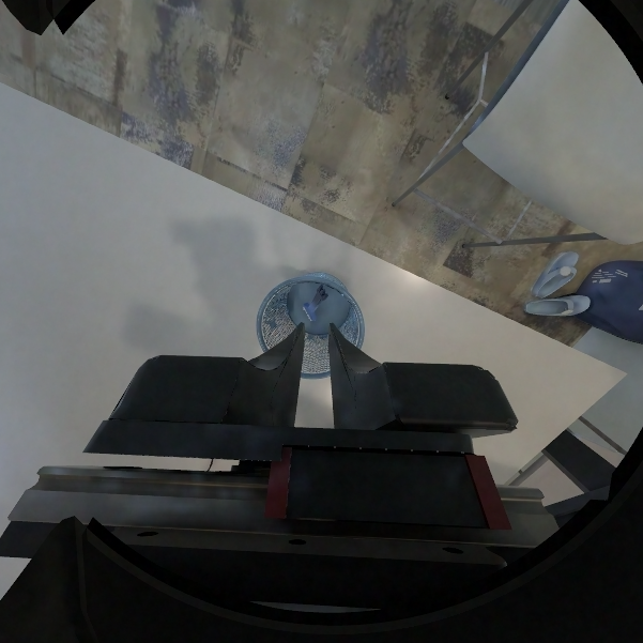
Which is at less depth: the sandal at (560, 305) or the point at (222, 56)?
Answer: the point at (222, 56)
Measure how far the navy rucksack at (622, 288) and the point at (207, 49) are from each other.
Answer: 239.1 centimeters
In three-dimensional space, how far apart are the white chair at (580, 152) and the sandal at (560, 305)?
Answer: 111.4 centimeters
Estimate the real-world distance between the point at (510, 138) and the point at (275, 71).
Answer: 118.6 centimeters
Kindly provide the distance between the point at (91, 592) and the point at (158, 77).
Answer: 183.5 centimeters
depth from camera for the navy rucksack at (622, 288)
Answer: 108.0 centimeters
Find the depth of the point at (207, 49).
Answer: 95.8 centimeters
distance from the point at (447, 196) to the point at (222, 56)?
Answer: 134.8 centimeters
